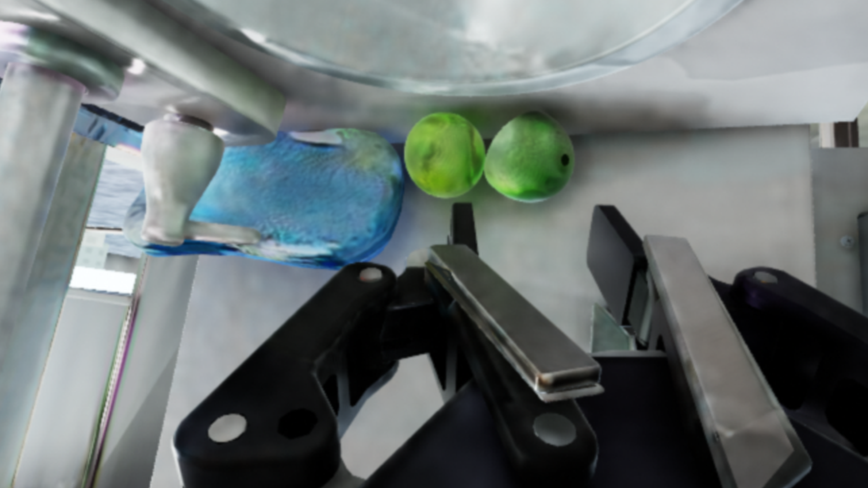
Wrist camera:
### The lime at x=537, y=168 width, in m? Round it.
Close to 0.03 meters.

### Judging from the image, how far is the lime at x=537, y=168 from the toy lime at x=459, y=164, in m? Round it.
Around 0.03 meters, point to point.

